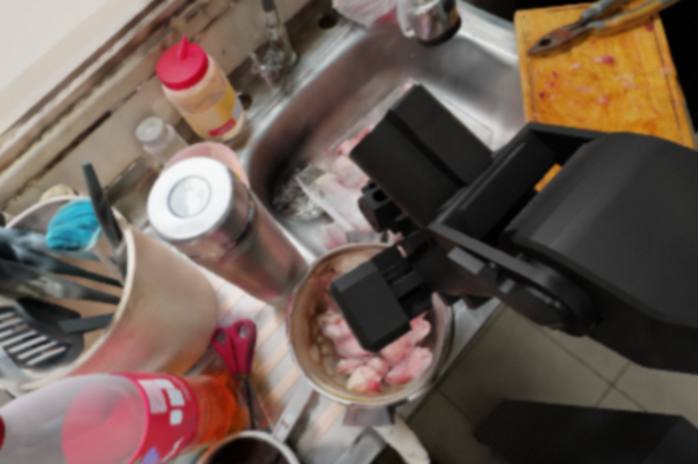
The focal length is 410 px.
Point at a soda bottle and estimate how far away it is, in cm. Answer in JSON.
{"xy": [99, 434], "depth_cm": 27.7}
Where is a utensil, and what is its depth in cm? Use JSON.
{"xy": [62, 288], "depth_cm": 42.6}
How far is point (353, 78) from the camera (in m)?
0.734
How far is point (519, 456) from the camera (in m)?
0.703
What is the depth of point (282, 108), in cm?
65.7
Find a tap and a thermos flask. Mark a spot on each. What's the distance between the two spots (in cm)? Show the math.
Tap: pixel (434, 13), depth ~ 37.9 cm
Thermos flask: pixel (272, 262), depth ~ 40.0 cm
Difference in the image plane ~ 27.6 cm
Depth difference = 40.0 - 37.9 = 2.1 cm
Distance = sqrt(difference in the image plane**2 + depth difference**2) = sqrt(27.6**2 + 2.1**2) = 27.7 cm
